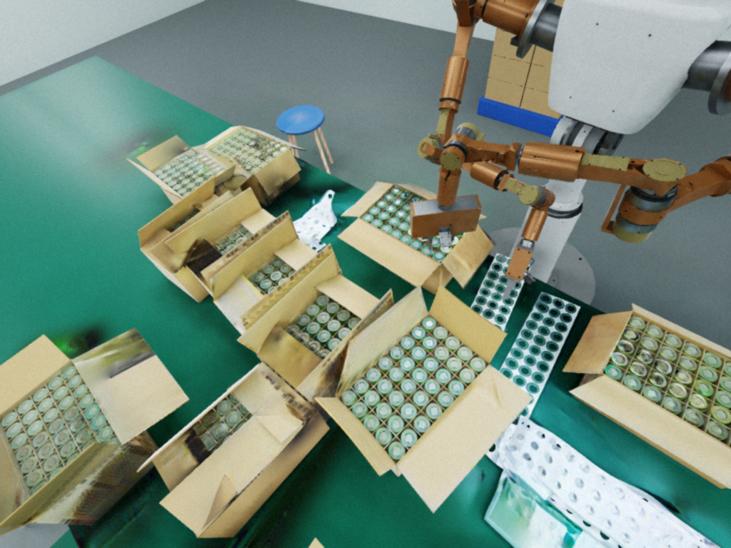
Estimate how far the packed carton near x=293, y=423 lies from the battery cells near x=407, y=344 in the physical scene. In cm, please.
30.2 cm
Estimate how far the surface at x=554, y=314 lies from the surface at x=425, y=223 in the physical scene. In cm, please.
48.4 cm
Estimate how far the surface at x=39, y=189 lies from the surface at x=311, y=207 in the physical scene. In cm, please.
132.4 cm
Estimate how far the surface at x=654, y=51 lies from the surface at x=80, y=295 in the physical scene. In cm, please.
173.0 cm
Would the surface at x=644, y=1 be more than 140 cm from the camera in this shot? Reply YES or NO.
NO
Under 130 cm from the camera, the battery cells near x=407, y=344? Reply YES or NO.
YES
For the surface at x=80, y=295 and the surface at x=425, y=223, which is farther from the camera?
the surface at x=80, y=295
